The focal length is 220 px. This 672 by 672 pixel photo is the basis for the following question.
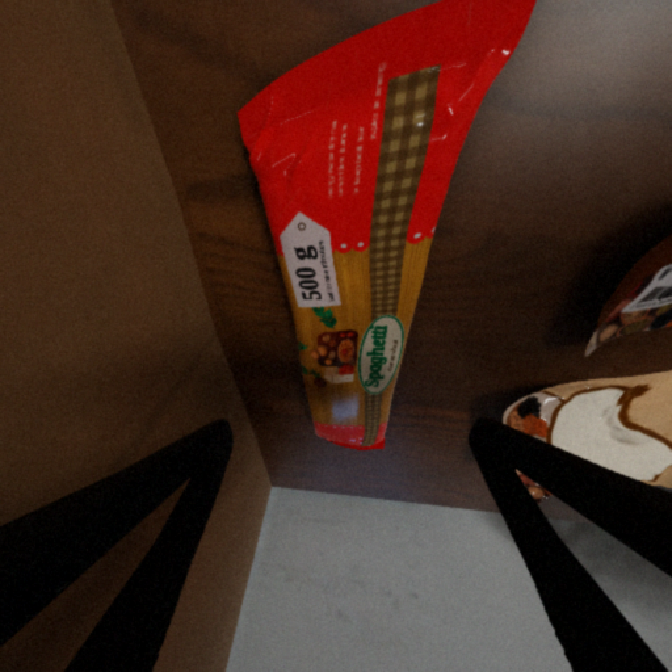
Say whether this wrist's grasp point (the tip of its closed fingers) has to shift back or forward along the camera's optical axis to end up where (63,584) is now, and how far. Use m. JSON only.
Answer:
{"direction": "back", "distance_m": 0.053}

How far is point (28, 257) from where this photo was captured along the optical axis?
70 millimetres

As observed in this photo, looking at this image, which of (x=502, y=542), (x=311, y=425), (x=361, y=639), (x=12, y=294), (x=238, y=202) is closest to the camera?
(x=12, y=294)

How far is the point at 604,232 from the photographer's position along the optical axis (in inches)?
4.84

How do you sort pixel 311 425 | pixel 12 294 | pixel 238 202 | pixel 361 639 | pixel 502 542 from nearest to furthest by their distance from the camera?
pixel 12 294, pixel 238 202, pixel 311 425, pixel 361 639, pixel 502 542

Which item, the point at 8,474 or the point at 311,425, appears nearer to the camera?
the point at 8,474

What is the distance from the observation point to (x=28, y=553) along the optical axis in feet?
0.106

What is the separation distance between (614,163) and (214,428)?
0.213m

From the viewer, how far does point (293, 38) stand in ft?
0.290

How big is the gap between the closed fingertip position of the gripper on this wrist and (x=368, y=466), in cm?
33.1

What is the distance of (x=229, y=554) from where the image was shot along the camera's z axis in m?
0.269

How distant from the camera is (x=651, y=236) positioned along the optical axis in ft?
0.402

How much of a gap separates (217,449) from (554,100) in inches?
7.76

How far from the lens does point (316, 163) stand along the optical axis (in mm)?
89

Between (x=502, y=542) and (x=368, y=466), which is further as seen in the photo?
(x=502, y=542)

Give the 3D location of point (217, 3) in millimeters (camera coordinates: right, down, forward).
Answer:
(-46, -129, 84)

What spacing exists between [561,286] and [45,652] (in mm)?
321

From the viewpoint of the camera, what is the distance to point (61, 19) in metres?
0.073

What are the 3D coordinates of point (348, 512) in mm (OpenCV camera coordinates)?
(26, 364, 449)

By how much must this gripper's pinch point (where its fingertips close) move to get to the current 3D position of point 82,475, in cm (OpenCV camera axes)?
(-12.0, 2.5, 0.9)

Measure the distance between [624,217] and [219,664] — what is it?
594 mm

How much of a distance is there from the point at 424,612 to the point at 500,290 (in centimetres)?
52.8

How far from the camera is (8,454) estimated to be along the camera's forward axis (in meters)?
0.073

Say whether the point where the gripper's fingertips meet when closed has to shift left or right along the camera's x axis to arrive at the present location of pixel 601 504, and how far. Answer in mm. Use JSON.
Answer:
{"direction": "right", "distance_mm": 50}

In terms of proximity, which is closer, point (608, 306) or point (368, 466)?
point (608, 306)

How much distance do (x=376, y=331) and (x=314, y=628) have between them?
19.69 inches

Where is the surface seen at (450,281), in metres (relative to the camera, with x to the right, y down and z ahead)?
(0.078, -0.037, 0.148)
